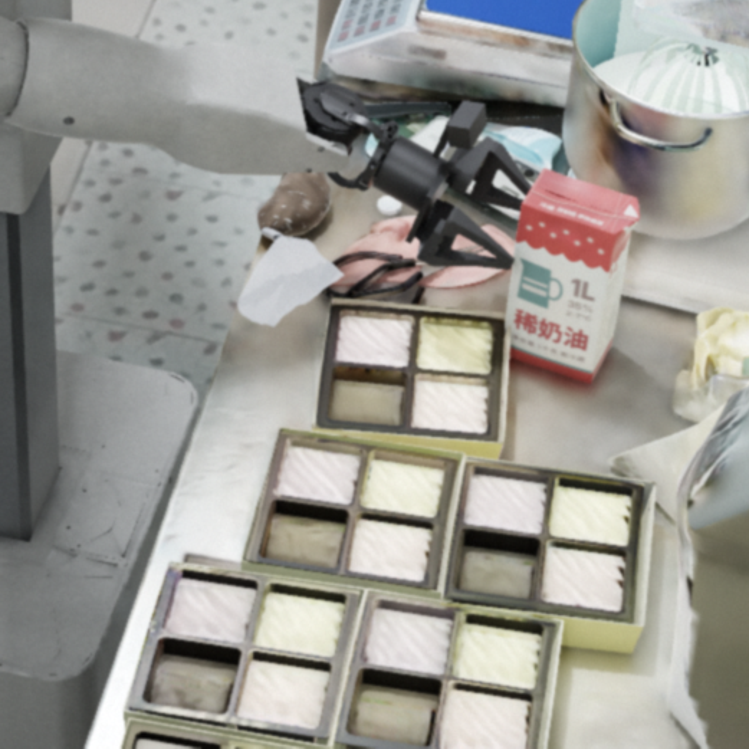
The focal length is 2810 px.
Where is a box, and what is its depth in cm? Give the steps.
Pixel: (460, 373)
Edge pixels: (322, 360), (507, 387)
Size in the image = sqrt((507 - 322)^2 + (387 - 360)^2) = 187 px
Physical size ≈ 17.8 cm
Distance from the camera = focal length * physical size / size in the image = 2810 * 17.8 / 187 = 267.5 cm
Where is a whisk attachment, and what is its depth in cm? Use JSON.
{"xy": [697, 58], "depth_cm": 275.7}
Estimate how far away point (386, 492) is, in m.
2.568
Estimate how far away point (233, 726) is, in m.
2.392
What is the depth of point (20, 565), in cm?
320.5
